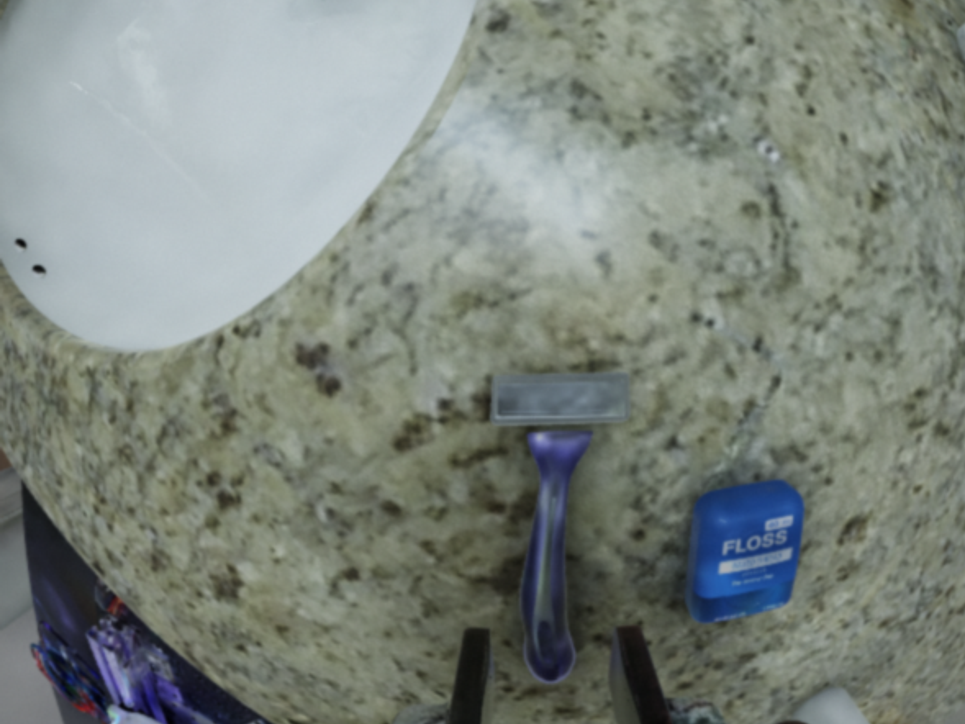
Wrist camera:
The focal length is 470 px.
> If the end effector wanted to touch the surface at (333, 518), how should it shift along each of its own axes?
A) 7.7 centimeters to the left, 1.3 centimeters up, 4.9 centimeters forward
B) 7.7 centimeters to the right, 1.3 centimeters up, 4.9 centimeters forward
A)
> need to line the fingers up with the blue floss container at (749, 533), which way, left or right?
A) right
B) left
A)
> What offset, measured in the gripper's frame, separates the fingertips from the purple razor seen at (548, 551)?
0.1 centimeters to the left, 2.0 centimeters up, 2.2 centimeters forward
> how far is the blue floss container in front of gripper along the direction its pointing
A) 1.6 centimeters
B) 0.9 centimeters
C) 2.8 centimeters
C)
> Let me know the depth of the surface at (813, 608).
A) 11.1 centimeters
B) 22.6 centimeters
C) 15.8 centimeters
C)
